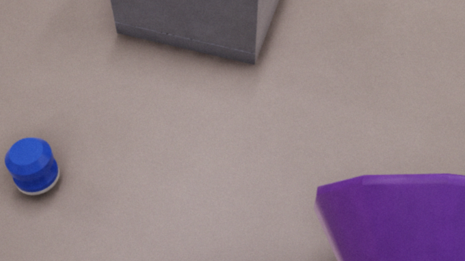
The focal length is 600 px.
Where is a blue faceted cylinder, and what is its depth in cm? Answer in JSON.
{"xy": [33, 171], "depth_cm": 16.9}
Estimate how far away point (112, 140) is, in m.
0.194
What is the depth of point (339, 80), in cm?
21.4
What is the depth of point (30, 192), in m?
0.176
